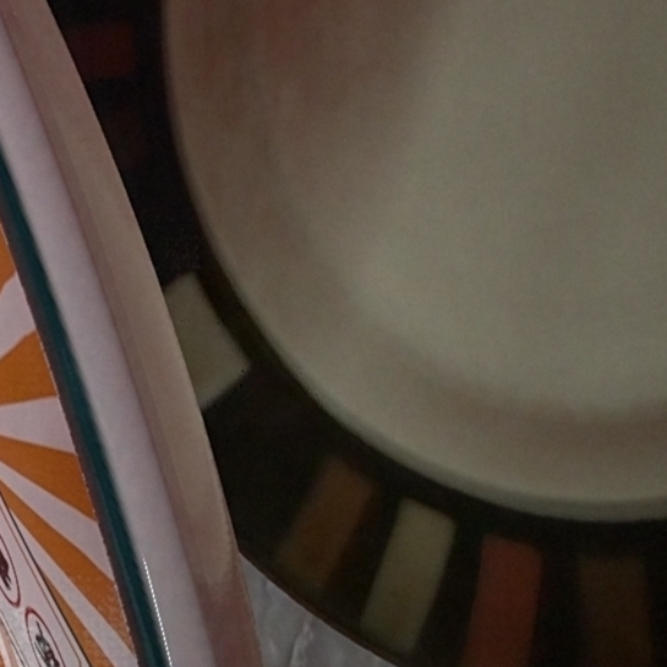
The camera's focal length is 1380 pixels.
Query: the depth at the surface at (181, 488) (centimeters)? Roughly is fine.
Result: Approx. 7 cm
Query: Tell which is farther away: the surface at (5, 503) or the surface at (312, 663).
Result: The surface at (312, 663)
Query: Does the gap between the lens and the surface at (542, 558) exceed 10 cm? Answer yes or no.
Result: Yes
Query: Check whether the distance from the camera to the surface at (339, 92) exceeds 40 cm. Answer yes or no.
Result: No
Query: What depth does the camera see the surface at (266, 484) at (centimeters)? Roughly is fine.
Result: Approx. 26 cm
Query: How far from the camera would you say the surface at (357, 100) is (centimeters)? Roughly is fine.
Result: Approx. 25 cm
